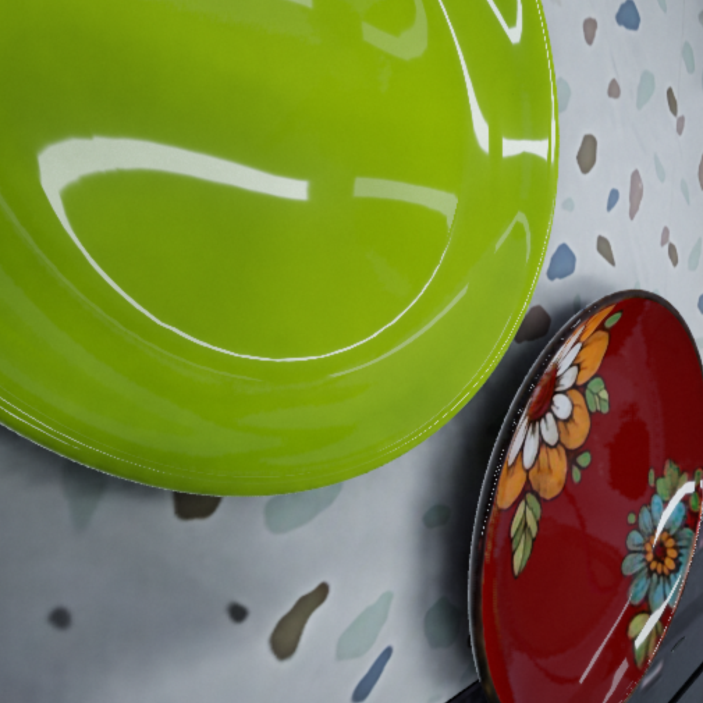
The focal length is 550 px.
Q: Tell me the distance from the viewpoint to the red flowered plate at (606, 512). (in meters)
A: 0.206
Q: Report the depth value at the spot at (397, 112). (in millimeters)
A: 130
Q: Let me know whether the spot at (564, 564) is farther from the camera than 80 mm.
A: Yes.
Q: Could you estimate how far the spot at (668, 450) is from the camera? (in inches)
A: 9.0
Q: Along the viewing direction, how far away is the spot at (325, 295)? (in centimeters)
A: 12.4
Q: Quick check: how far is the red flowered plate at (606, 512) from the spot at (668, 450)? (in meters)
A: 0.052
